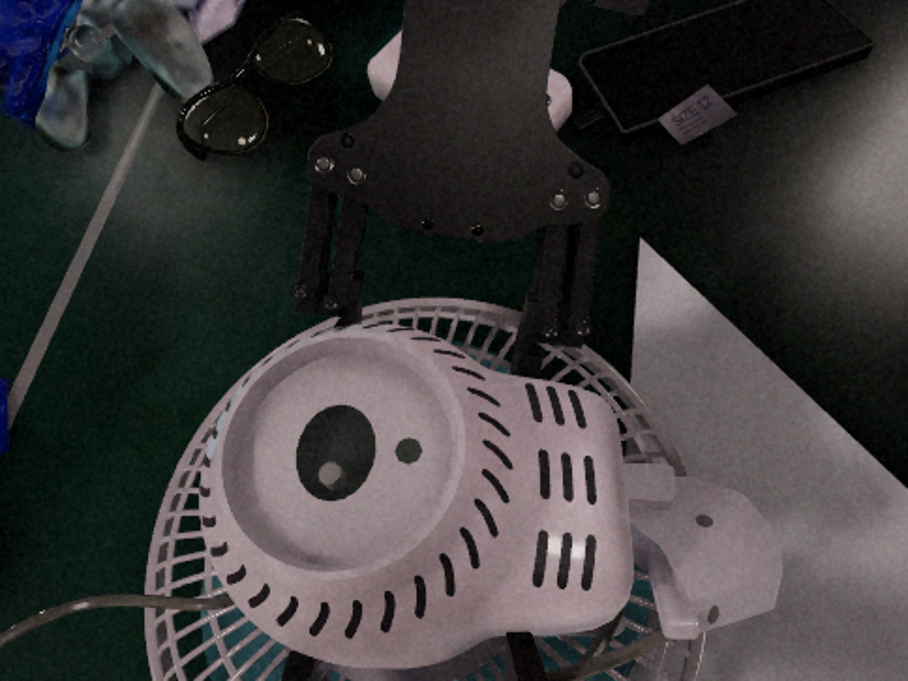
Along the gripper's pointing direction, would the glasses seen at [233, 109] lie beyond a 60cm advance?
no
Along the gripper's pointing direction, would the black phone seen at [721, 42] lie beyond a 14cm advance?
yes
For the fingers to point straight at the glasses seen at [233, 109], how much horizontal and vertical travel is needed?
left: 11.4cm, up: 18.7cm
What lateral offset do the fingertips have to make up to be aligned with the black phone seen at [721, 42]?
right: 20.1cm
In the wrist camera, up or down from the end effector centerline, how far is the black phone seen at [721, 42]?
up: 22.4cm
